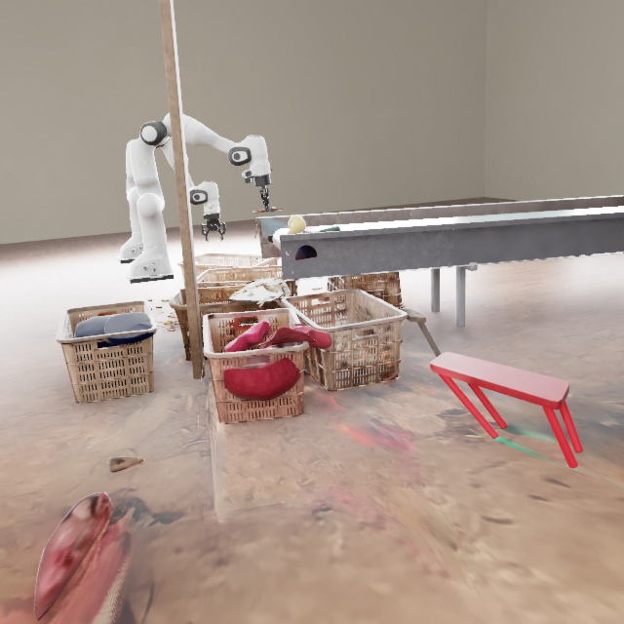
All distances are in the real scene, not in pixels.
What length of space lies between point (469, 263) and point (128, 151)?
1.886 meters

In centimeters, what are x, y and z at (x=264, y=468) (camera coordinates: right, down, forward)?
(-14.2, 47.0, 198.7)

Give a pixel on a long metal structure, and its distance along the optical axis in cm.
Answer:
(490, 208), 362.7 cm

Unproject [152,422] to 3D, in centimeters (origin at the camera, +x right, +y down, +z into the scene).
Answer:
(-56.7, 39.3, 235.2)

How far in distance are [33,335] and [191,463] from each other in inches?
73.99

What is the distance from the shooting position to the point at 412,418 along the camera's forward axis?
2.277m

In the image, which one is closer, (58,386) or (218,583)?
(218,583)

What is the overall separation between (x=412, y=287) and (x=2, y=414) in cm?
253.3

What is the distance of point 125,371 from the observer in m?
2.567

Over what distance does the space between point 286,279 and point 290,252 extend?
12.1 centimetres

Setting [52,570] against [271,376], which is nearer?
[52,570]

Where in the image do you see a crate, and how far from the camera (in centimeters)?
(253, 410), 231.0 centimeters

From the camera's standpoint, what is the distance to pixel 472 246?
10.124 feet

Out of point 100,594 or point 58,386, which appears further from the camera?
point 58,386

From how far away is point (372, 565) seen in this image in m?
1.516

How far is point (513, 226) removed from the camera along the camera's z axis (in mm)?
3115

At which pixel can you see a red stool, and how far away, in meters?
[489, 376], 2.054 meters

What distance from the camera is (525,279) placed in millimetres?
4241

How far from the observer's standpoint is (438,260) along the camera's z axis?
3.060 meters

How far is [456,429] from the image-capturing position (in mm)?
2180
